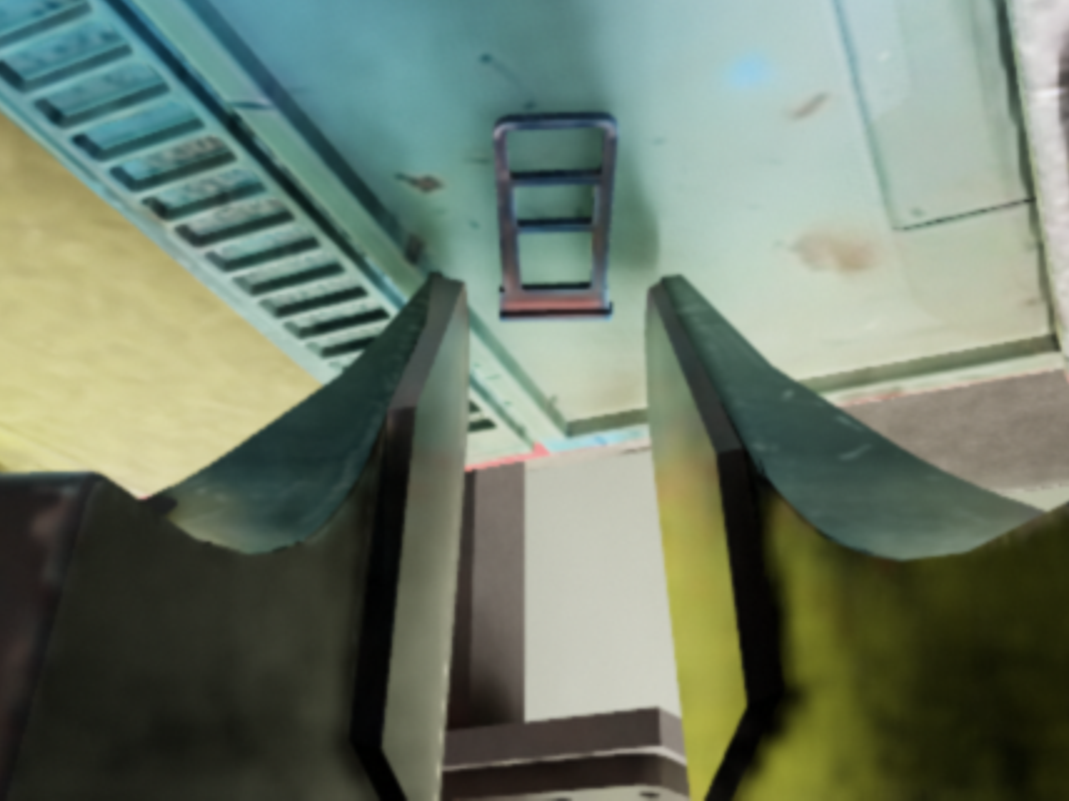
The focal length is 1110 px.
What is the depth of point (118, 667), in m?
0.039
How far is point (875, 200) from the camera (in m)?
0.141
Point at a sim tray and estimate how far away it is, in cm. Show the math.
Position in the image: (560, 300)
Endpoints: (497, 217), (611, 217)
Apparent size = 611 - 497 = 114 px
Real size ≈ 1.5 cm
Depth = focal length × real size / apparent size = 1110 × 1.5 / 114 = 14.6 cm
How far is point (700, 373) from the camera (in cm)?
10.6
